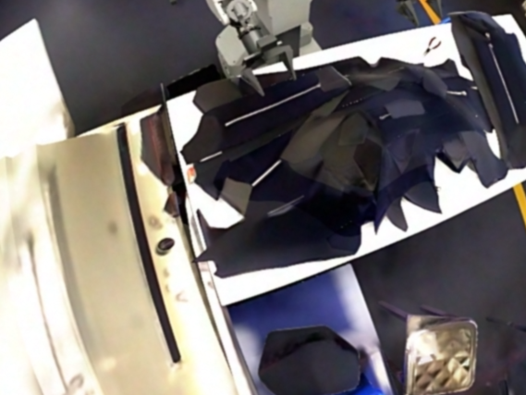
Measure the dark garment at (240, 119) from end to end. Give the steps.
Actual size ≈ 49.9 cm
Opposite edges: (185, 143), (343, 77)
Size in the image = sqrt((343 - 185)^2 + (143 - 77)^2) = 171 px
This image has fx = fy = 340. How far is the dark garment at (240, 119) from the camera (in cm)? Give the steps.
Depth = focal length * actual size / size in the image = 340 * 49.9 / 171 = 99.2 cm
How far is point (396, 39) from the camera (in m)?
1.031
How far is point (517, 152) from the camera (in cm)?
93.6
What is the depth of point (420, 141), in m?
0.843
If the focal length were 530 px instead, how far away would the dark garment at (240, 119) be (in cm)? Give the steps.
Depth = focal length * actual size / size in the image = 530 * 49.9 / 171 = 154.7 cm
